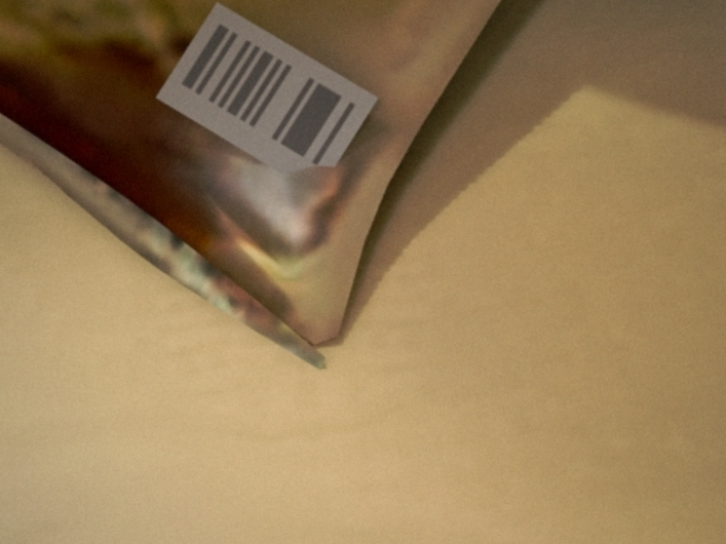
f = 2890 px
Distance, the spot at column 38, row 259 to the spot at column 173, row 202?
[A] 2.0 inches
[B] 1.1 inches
[B]
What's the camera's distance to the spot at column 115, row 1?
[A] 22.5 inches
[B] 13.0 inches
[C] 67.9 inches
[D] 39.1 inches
[A]
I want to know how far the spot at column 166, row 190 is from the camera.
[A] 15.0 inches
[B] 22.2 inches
[B]
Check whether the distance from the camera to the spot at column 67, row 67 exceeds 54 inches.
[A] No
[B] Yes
[A]
